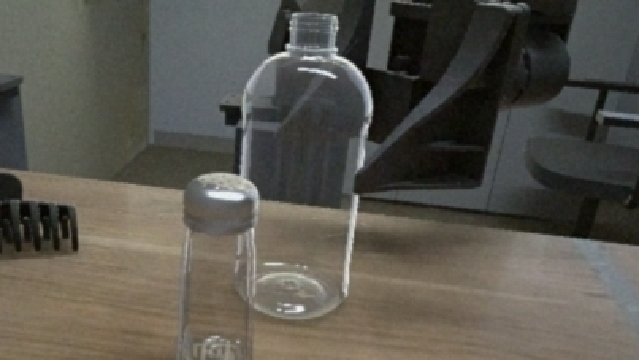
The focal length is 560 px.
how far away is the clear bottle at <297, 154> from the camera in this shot Estimated at 11.3 inches.
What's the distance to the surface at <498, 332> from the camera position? That's 13.5 inches.
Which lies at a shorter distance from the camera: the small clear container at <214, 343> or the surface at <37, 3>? The small clear container at <214, 343>.
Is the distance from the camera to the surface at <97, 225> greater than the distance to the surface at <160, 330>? Yes
